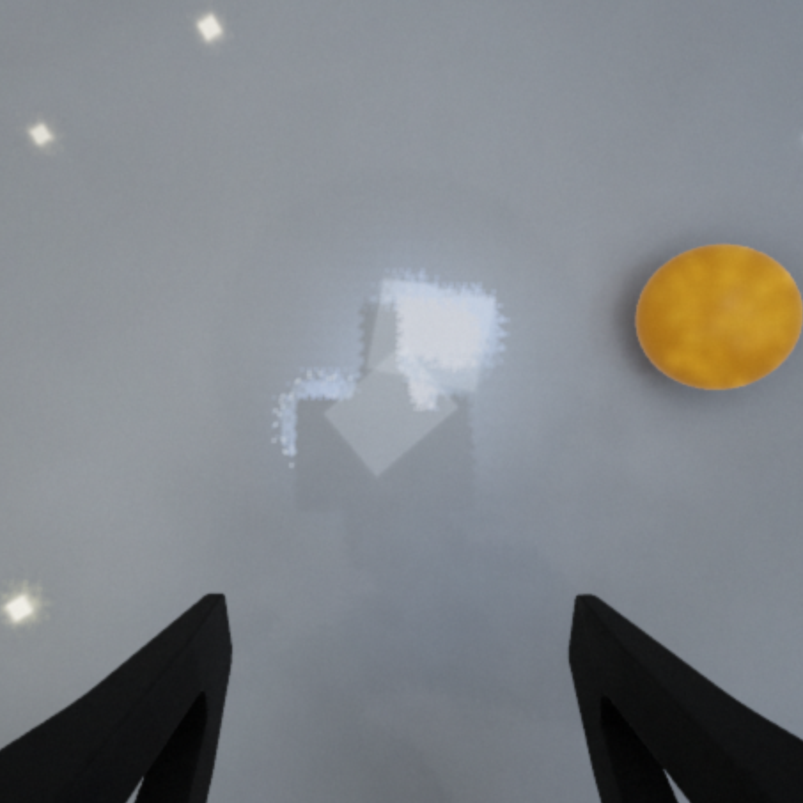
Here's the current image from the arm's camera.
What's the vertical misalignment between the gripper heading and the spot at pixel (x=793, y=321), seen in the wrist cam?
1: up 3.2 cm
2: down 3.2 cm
1

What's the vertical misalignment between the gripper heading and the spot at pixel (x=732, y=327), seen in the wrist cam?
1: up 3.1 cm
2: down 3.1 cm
1

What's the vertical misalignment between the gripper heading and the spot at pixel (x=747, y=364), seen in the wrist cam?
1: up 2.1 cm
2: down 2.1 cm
1

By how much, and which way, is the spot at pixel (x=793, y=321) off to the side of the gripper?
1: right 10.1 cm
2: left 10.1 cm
1

